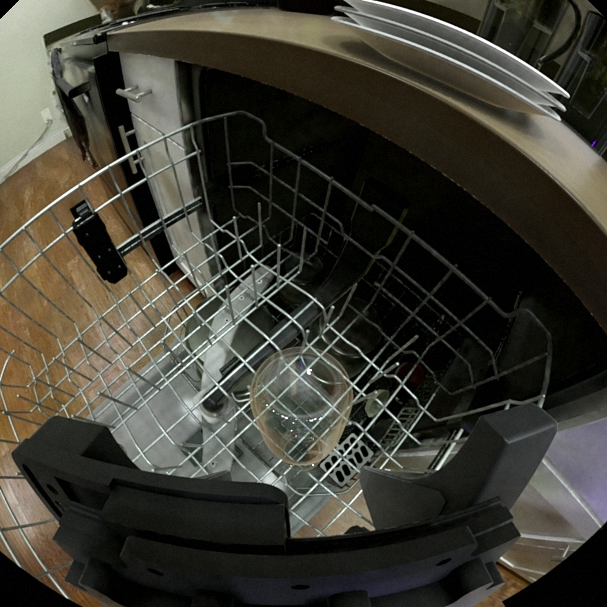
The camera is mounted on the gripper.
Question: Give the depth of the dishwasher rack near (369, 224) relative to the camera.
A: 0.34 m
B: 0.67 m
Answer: A

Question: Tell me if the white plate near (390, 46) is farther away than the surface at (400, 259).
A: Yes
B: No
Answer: B

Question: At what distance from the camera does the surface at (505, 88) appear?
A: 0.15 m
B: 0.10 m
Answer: B

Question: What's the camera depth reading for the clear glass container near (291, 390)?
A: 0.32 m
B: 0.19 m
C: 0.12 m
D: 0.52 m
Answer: B

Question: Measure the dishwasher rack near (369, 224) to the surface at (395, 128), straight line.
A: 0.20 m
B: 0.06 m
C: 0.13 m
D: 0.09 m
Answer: A

